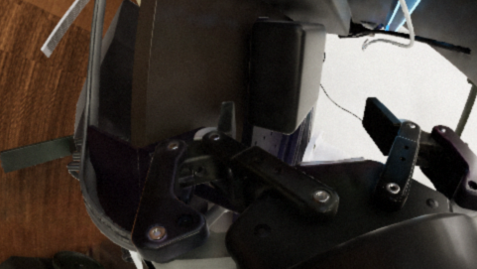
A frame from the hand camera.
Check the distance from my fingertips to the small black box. 5 centimetres.
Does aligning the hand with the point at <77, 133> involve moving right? Nope.
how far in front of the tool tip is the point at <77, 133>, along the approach 7 centimetres.
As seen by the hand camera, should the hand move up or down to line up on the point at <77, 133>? Down.
